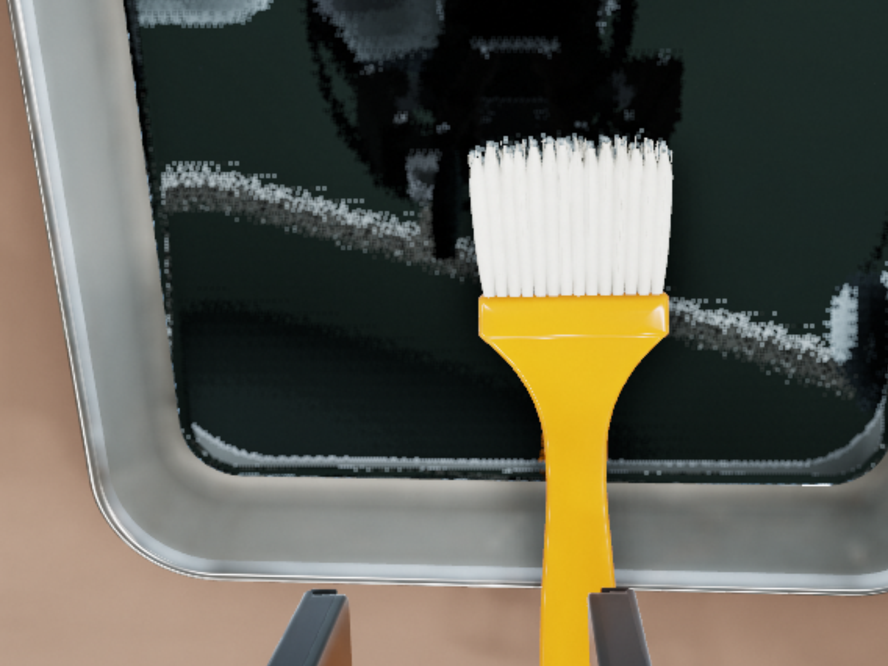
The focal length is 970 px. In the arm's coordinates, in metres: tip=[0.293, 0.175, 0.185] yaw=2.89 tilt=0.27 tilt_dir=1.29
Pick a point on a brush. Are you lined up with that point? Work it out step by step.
Brush: pixel (543, 244)
Where the gripper would land: (494, 364)
Gap right in the image ≈ 0.013 m
Gap up in the image ≈ 0.035 m
Image right, in the arm's axes = (cos(yaw), sin(yaw)) = (cos(2.89), sin(2.89)) = (-0.969, 0.249)
Image up, in the arm's axes = (-sin(yaw), cos(yaw)) = (-0.249, -0.969)
Move = gap right × image right + gap up × image up = 0.013 × (-0.969, 0.249) + 0.035 × (-0.249, -0.969) = (-0.021, -0.031) m
Goal = tip + move = (0.293, 0.175) + (-0.021, -0.031) = (0.272, 0.144) m
Length of the move = √((-0.021)² + (-0.031)²) = 0.037 m
Lined up (within 0.02 m)? 0.037 ≥ 0.02, so no
